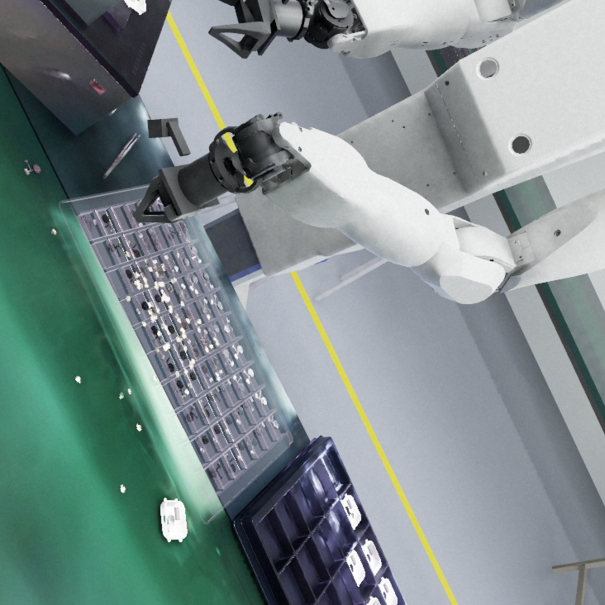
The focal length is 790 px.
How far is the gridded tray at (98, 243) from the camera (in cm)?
110.2
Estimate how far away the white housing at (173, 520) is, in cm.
93.6
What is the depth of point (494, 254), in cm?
118.6
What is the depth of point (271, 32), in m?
1.206
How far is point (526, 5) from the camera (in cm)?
141.2
